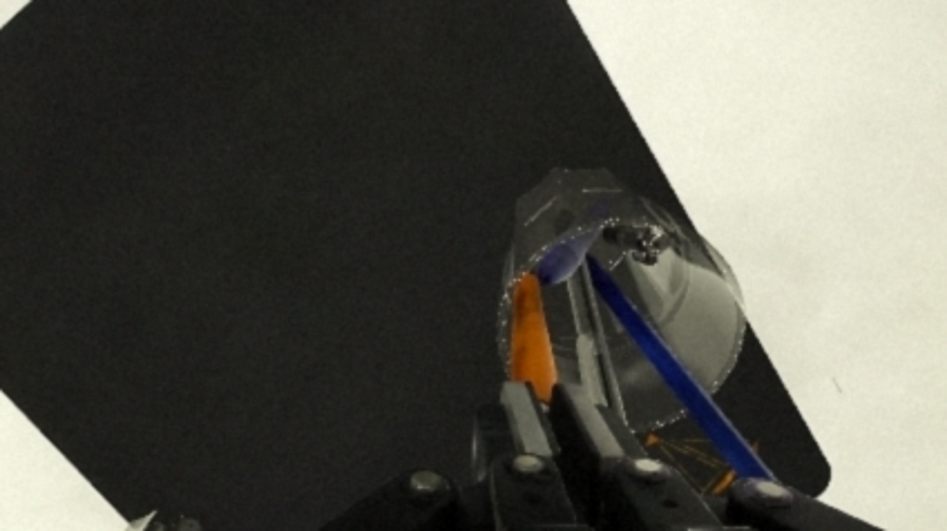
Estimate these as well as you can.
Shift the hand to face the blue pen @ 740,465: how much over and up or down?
6.5 cm right and 2.9 cm down
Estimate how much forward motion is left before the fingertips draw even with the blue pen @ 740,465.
2.9 cm
